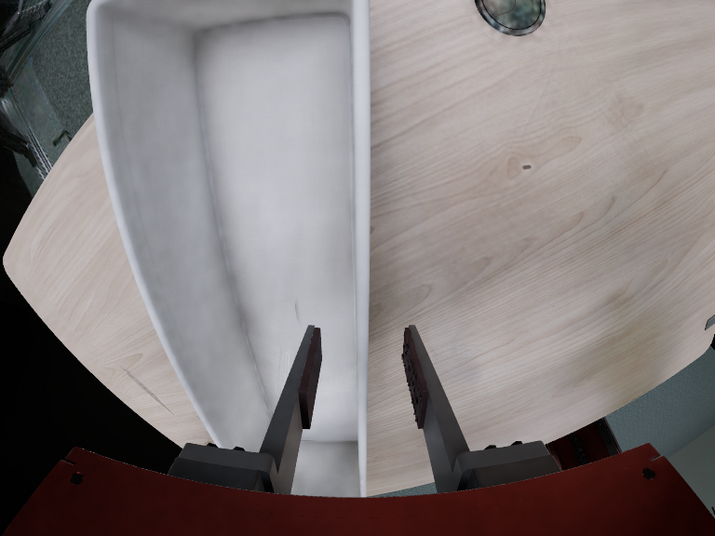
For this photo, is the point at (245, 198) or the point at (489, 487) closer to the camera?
The point at (489, 487)
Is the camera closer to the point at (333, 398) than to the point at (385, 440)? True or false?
True
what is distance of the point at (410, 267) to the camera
Roughly 242 millimetres
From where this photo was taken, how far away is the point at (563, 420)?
Roughly 362 millimetres
